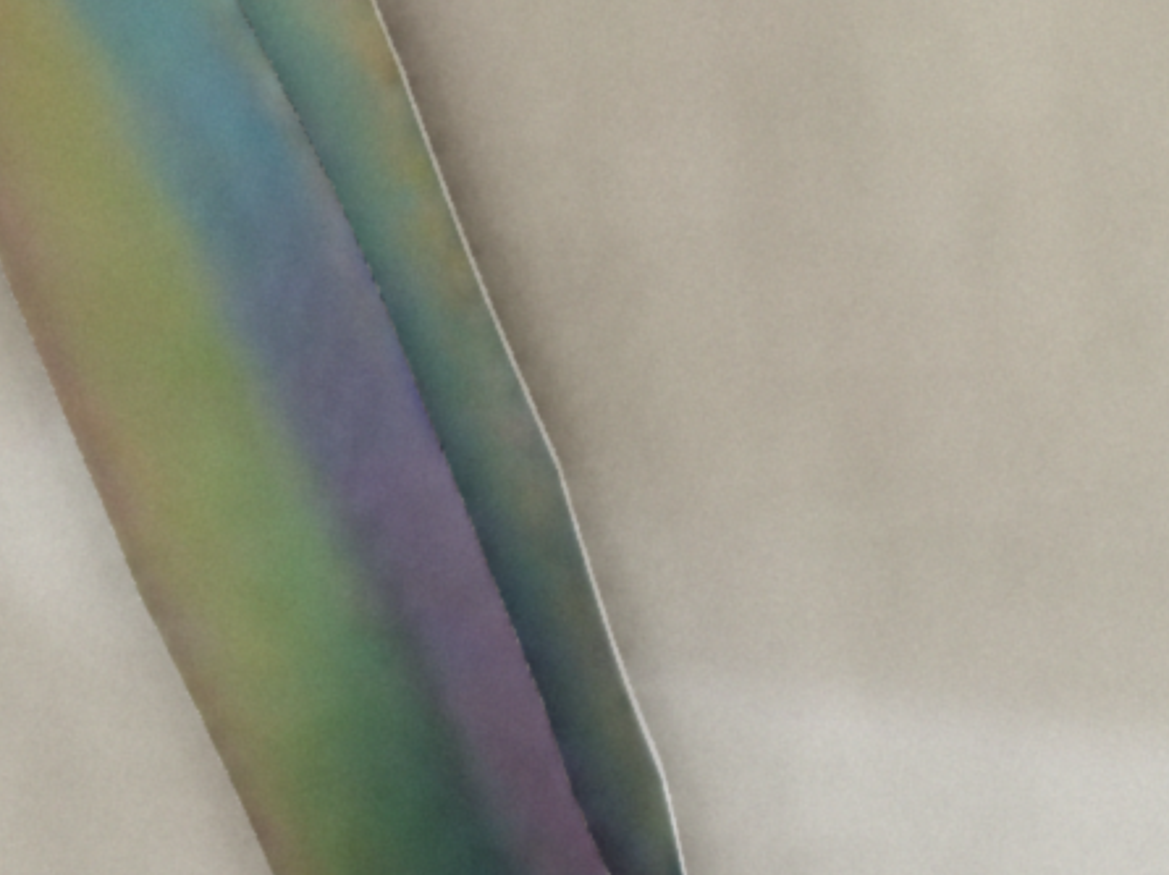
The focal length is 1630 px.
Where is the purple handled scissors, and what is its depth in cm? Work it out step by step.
Pixel: (305, 444)
Opposite edges: (144, 605), (550, 445)
Size in the image = sqrt((550 - 144)^2 + (605 - 445)^2) = 436 px
True size: about 2.1 cm
Distance from the camera = focal length * true size / size in the image = 1630 * 2.1 / 436 = 7.9 cm
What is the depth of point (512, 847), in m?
0.082
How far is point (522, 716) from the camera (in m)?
0.081
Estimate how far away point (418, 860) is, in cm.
8.2
